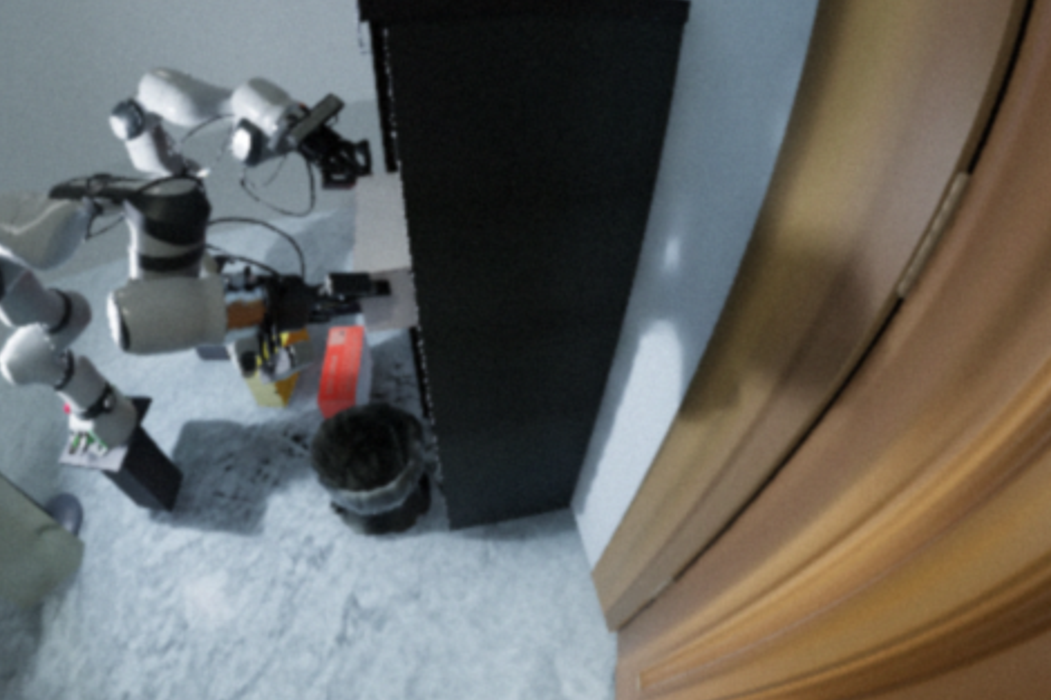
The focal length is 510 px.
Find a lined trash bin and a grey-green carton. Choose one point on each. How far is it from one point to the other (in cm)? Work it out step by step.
Lined trash bin: at (372, 434), depth ≈ 130.3 cm
Grey-green carton: at (21, 551), depth ≈ 95.5 cm
Offset across the image ≈ 105.7 cm
Depth offset = 130.3 - 95.5 = 34.8 cm
Distance = sqrt(offset across the image^2 + depth offset^2) = sqrt(105.7^2 + 34.8^2) = 111.3 cm
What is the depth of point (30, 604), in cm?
103.4
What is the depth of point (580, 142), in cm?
53.6
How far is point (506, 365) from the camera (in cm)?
81.8
